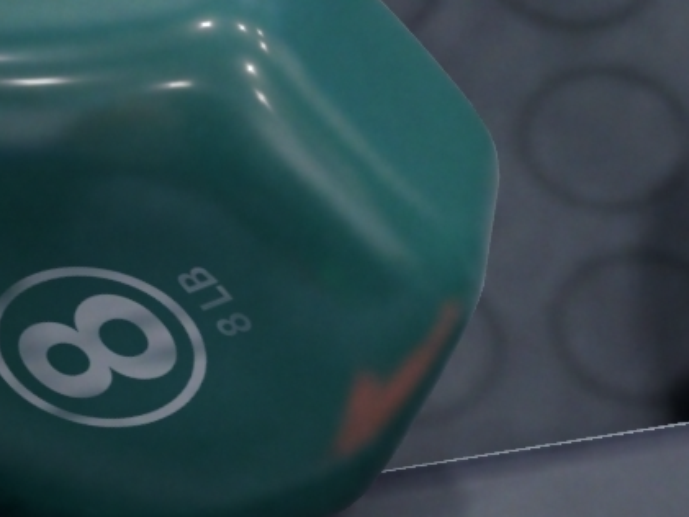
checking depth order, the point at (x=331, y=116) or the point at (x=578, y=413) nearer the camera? The point at (x=331, y=116).
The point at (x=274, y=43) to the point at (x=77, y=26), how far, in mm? 22 mm.
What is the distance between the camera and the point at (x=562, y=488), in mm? 499 mm.
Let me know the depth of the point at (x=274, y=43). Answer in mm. 435 mm.
